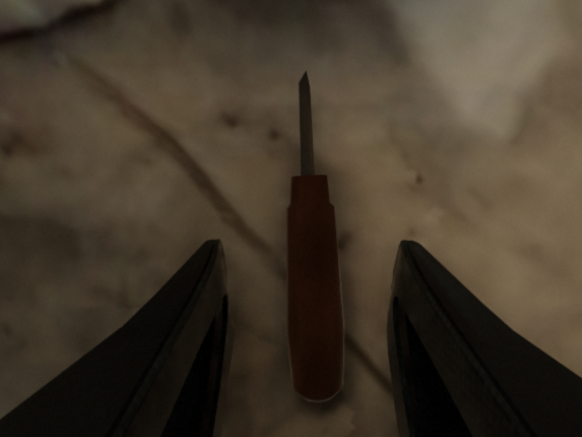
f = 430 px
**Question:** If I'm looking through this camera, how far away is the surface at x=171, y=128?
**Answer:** Around 4 in

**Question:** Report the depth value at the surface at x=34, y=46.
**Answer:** Around 4 in

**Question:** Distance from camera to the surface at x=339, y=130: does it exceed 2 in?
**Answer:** Yes

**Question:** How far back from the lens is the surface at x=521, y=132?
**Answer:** Around 4 in

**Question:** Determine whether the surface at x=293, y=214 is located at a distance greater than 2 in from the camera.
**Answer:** Yes

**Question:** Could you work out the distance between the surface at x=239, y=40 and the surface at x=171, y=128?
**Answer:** Around 1 in

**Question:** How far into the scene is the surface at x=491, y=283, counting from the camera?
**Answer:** Around 4 in

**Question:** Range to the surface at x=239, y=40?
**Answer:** Around 4 in

